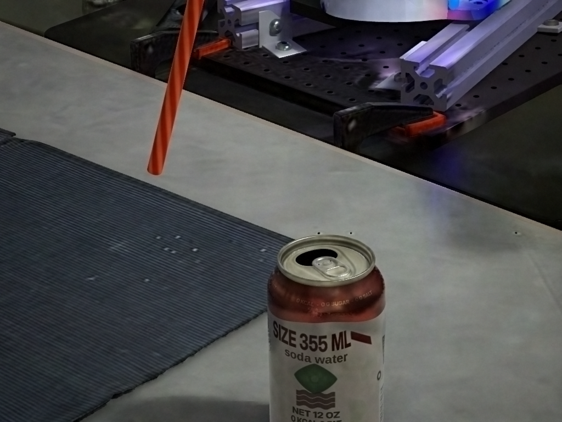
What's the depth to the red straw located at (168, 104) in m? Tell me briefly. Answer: Approximately 0.96 m.
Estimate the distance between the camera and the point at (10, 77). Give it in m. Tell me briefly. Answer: About 1.52 m.
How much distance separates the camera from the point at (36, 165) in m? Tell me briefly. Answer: Approximately 1.35 m.
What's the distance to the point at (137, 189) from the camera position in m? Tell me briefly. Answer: Close to 1.31 m.
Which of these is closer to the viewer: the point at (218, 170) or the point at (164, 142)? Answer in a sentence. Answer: The closer one is the point at (164, 142).
